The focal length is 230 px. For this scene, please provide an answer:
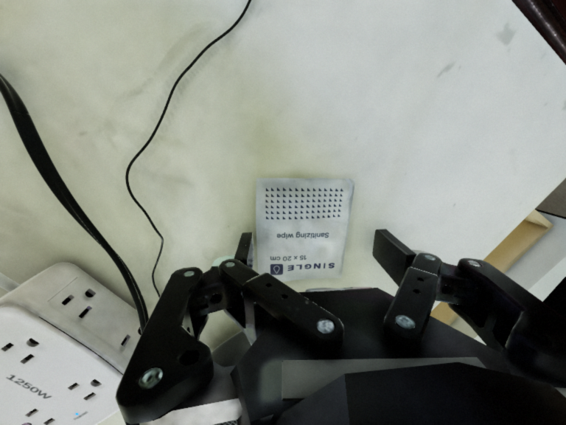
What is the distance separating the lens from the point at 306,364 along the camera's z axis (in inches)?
2.51

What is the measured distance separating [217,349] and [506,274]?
35.2cm

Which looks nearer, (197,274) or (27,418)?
(197,274)

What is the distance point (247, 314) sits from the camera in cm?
9.7

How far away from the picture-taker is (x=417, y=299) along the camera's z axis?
0.082m

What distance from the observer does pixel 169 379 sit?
0.197 feet

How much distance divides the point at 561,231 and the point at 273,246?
0.342 m

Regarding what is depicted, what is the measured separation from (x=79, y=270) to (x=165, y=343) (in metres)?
0.138

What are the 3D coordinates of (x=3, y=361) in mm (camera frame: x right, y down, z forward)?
(-165, 88, 133)

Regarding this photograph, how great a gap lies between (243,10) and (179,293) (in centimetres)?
14.3

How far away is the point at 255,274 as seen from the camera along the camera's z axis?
103 millimetres

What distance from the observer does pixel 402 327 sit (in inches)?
2.77

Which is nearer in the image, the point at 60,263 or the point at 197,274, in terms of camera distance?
the point at 197,274

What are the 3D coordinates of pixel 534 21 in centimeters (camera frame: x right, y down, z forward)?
(72.2, -54.7, 64.7)

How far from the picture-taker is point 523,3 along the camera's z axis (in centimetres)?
62.4

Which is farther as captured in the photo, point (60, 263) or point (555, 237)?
point (555, 237)

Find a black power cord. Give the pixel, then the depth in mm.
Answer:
(43, 168), 103 mm

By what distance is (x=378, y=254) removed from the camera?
15.5 cm
